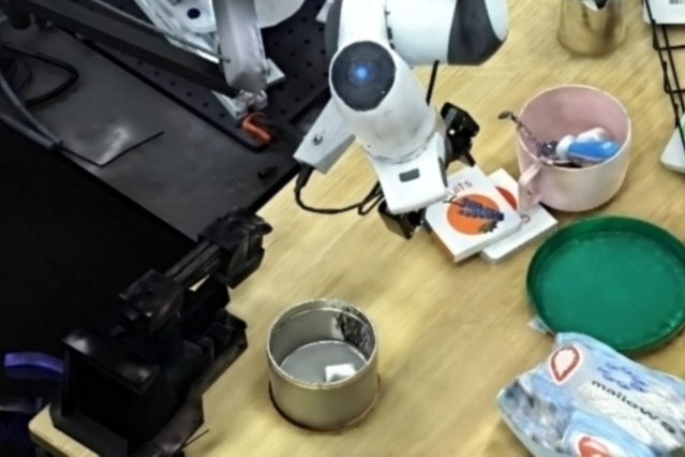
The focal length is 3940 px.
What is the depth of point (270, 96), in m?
4.51
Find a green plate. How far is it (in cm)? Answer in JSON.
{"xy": [597, 282], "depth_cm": 427.3}
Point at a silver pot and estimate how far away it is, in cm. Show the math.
Pixel: (298, 373)
Opposite edges: (319, 298), (327, 432)
Span in the image = √((327 − 319)² + (432 − 298)²) = 134 px
Real span ≈ 14.1 cm
Distance = focal length × real span ÷ span in the image = 3940 × 14.1 ÷ 134 = 414.6 cm
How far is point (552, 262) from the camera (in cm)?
429.3
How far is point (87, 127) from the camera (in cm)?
448.7
